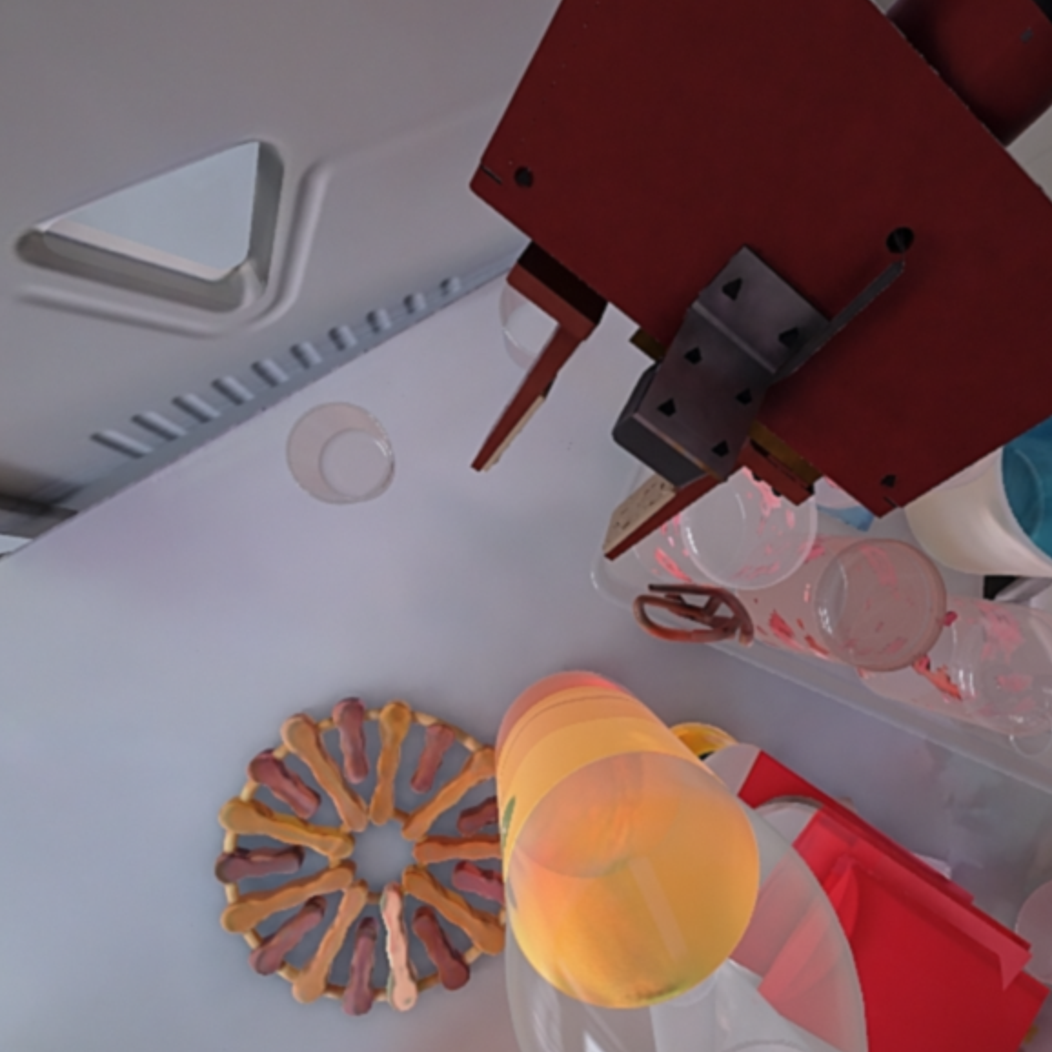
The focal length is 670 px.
**Which is closer to the camera if you compare the orange juice bottle at <736, 950> and the clear wine glass at <1041, 920>?**
the orange juice bottle

**Give me the range from the camera to the small clear glass at <326, 448>. (Unit: inches) No need to be exact. Spell it out.**
thirteen inches

**Hey, how wide's the small clear glass at <326, 448> in inches? No need to be exact. Spell it out.**
two inches

**Find the real distance, not the image one, between the brown hair clip at <741, 616> and the small clear glass at <326, 448>. (Unit: inches) No need to be exact. Spell it out.**
nine inches

**I want to know how far the round wooden trivet at <485, 883> is from the camera. (Unit: inches) No need to be exact. Spell it out.**
fourteen inches

